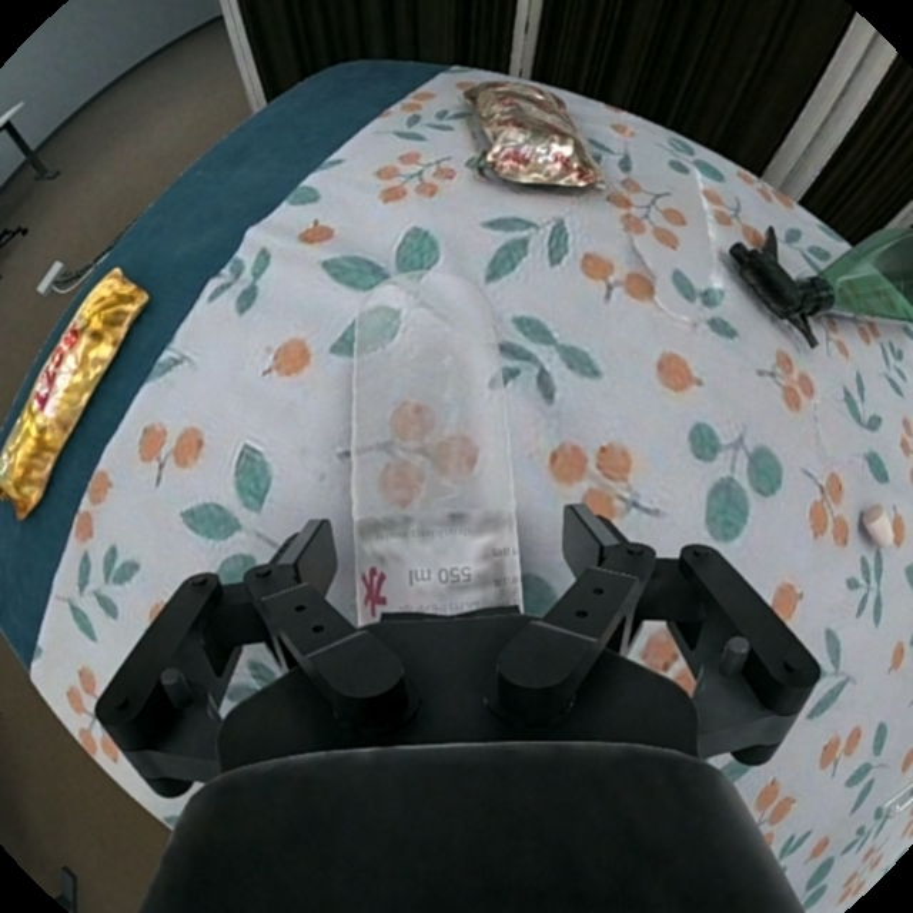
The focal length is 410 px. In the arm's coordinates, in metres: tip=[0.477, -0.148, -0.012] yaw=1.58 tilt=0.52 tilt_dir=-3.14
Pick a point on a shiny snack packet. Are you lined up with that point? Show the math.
Shiny snack packet: pixel (529, 133)
Spot straight below the gripper: (449, 536)
Error right in the picture: about 0.070 m
Error up in the picture: about 0.263 m
Picture right, in the arm's axes = (cos(yaw), sin(yaw)) = (cos(1.58), sin(1.58)) = (-0.009, 1.000)
Picture up, in the arm's axes = (-sin(yaw), cos(yaw)) = (-1.000, -0.009)
Move = error right * picture right + error up * picture up = 0.070 * (-0.009, 1.000) + 0.263 * (-1.000, -0.009) = (-0.264, 0.068) m
Goal = tip + move = (0.477, -0.148) + (-0.264, 0.068) = (0.213, -0.080) m
Distance to move = sqrt((-0.264)^2 + 0.068^2) = 0.273 m
Lined up (within 0.02 m)? 0.273 >= 0.02, so no
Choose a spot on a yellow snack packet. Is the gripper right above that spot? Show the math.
Yellow snack packet: pixel (29, 442)
Spot straight below the gripper: (449, 536)
Error right in the picture: about -0.284 m
Error up in the picture: about 0.058 m
Picture right, in the arm's axes = (cos(yaw), sin(yaw)) = (cos(1.58), sin(1.58)) = (-0.009, 1.000)
Picture up, in the arm's axes = (-sin(yaw), cos(yaw)) = (-1.000, -0.009)
Move = error right * picture right + error up * picture up = -0.284 * (-0.009, 1.000) + 0.058 * (-1.000, -0.009) = (-0.055, -0.285) m
Goal = tip + move = (0.477, -0.148) + (-0.055, -0.285) = (0.422, -0.433) m
Distance to move = sqrt((-0.055)^2 + (-0.285)^2) = 0.290 m
Lined up (within 0.02 m)? 0.290 >= 0.02, so no
